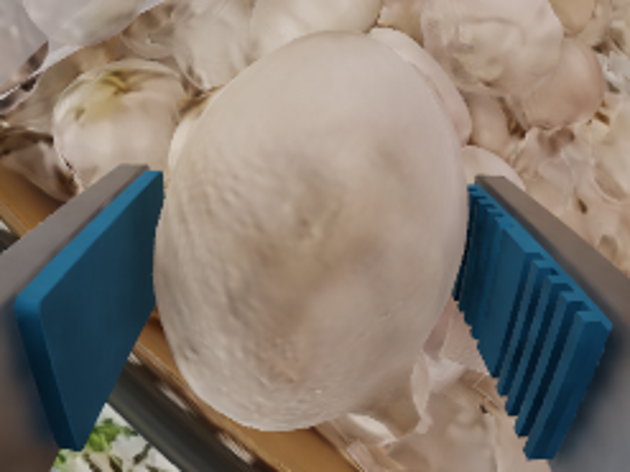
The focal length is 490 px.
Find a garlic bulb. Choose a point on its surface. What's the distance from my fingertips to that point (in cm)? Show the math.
Where the fingertips would meet: at (311, 229), depth ≈ 8.8 cm
Garlic bulb: at (317, 271), depth ≈ 5.8 cm
Ahead = object depth − fingertip depth = 5.8 − 8.8 = -3.0 cm
Right of the fingertips ≈ -0.2 cm
Down from the fingertips ≈ 0.4 cm
Distance = √(ahead² + right² + down²) = √((-3.0)² + (-0.2)² + 0.4²) = 3.0 cm
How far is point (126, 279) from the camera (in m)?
0.07
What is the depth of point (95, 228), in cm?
6.0
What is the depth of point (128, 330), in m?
0.07
